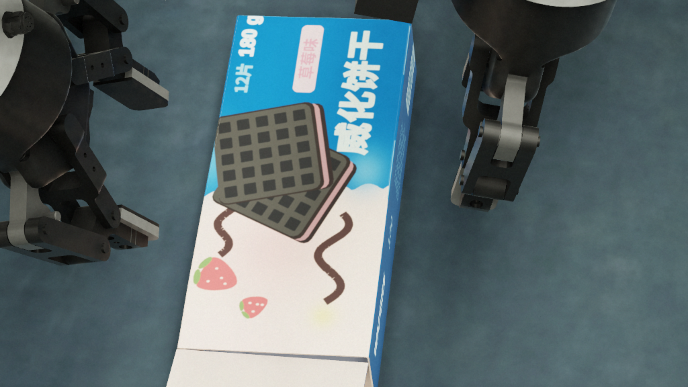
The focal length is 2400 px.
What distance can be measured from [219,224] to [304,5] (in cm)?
18.8

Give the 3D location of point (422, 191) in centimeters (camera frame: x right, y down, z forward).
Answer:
(4.2, -0.1, 126.8)

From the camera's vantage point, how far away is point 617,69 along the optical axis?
1304 mm

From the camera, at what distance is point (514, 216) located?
1254 mm

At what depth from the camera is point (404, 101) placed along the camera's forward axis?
126.4 cm

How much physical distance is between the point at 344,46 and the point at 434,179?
3.34 inches

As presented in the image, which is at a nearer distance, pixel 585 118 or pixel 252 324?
pixel 252 324

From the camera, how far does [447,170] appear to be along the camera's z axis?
1.275 m

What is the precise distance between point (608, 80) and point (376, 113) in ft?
0.458

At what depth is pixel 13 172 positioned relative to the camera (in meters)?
1.080

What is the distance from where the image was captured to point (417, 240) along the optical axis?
125.1cm

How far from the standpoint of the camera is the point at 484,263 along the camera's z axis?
123.9 centimetres

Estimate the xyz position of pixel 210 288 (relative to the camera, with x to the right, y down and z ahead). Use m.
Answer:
(-0.066, 0.047, 1.190)

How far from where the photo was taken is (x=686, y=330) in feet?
3.953

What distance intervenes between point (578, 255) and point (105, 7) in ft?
0.923

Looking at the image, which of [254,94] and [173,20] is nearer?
[254,94]

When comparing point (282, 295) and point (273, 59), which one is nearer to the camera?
point (282, 295)

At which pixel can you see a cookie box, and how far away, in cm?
(276,259), 119.7 cm
